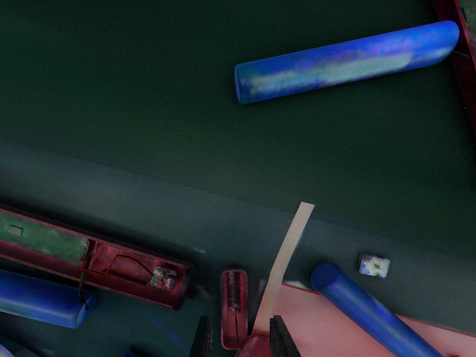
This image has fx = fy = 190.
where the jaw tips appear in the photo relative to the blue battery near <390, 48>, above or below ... below
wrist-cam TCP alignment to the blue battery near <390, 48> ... right by 3.7 inches and up by 7.3 inches
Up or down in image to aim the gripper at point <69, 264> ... up
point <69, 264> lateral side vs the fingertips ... left
